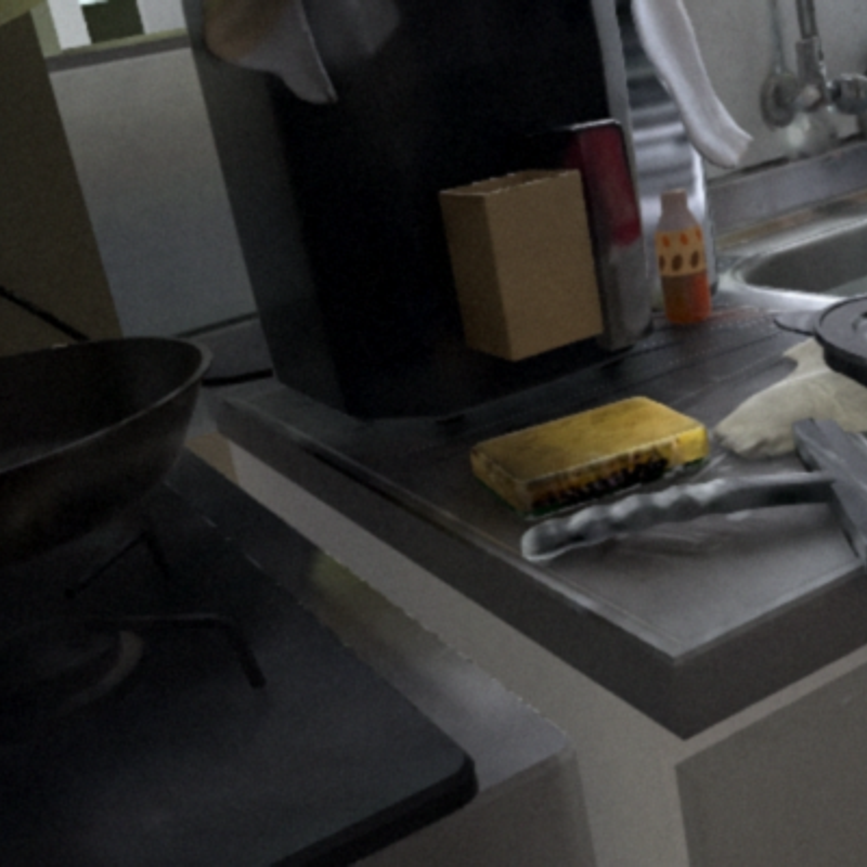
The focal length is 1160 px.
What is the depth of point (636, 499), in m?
0.492
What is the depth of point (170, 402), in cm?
55.1
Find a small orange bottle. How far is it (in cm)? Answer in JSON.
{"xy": [686, 241], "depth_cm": 78.5}
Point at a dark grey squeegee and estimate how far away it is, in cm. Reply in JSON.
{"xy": [852, 460], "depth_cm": 49.7}
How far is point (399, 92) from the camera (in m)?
0.609
